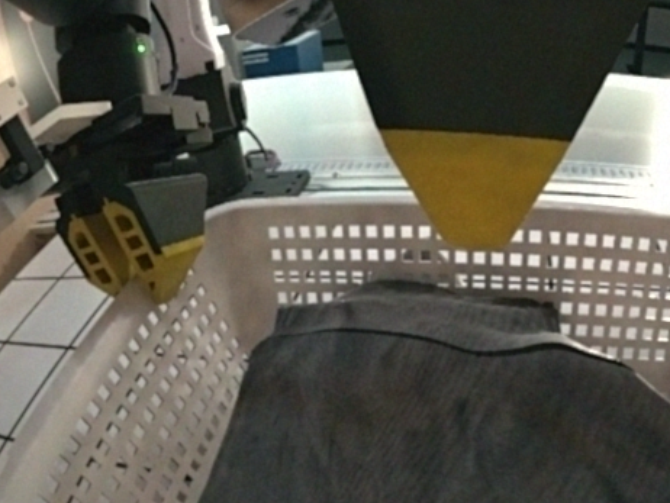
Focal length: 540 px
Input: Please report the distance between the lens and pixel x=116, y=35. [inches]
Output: 10.1in
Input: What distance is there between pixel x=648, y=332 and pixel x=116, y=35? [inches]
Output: 15.0in
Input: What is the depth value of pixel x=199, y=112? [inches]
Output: 11.0in
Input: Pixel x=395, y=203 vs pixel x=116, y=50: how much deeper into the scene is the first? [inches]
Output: 1.8in
